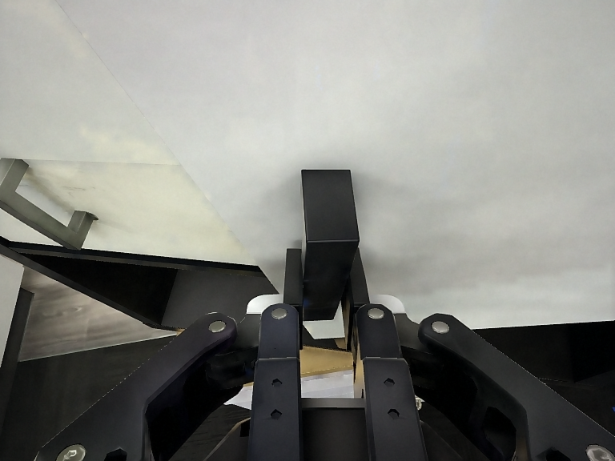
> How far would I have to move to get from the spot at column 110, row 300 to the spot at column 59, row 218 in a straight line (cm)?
30.3
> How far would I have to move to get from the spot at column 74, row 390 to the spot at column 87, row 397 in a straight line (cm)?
7.0
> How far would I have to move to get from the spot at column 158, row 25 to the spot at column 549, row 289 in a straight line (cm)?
25.5
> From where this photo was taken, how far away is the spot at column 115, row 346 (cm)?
176.0
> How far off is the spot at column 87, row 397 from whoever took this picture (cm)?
167.7
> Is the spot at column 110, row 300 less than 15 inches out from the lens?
No
